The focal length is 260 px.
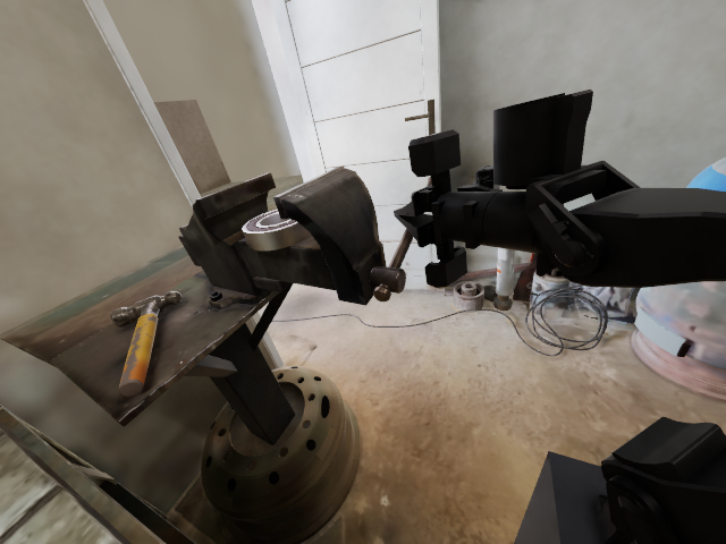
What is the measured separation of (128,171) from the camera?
83.2 centimetres

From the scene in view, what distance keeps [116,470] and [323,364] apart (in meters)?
0.865

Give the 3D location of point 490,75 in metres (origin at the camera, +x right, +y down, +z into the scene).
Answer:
(0.571, -0.880, 1.185)

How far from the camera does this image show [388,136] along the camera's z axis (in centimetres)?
139.4

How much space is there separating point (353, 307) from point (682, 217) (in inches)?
69.60

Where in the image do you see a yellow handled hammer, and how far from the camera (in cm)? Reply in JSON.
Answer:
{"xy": [152, 309], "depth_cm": 44.6}

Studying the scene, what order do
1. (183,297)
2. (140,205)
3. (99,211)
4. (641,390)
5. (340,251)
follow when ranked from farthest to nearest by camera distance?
(641,390) > (140,205) > (99,211) > (183,297) > (340,251)

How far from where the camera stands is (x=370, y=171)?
1.536m

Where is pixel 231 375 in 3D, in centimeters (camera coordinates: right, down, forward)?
(-36.9, 29.2, 74.6)

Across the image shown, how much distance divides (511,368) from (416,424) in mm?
529

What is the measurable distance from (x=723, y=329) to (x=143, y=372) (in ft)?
4.993

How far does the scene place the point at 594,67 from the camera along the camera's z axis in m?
1.051

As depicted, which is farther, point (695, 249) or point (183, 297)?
point (183, 297)

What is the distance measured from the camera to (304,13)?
1.243 metres

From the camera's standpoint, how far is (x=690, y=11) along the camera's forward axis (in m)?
0.900

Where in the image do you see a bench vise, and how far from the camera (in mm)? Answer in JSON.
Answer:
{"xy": [218, 223], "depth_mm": 384}

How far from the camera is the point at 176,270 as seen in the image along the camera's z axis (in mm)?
697

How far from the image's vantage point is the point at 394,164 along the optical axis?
1.462 m

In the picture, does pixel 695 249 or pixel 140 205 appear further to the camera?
pixel 140 205
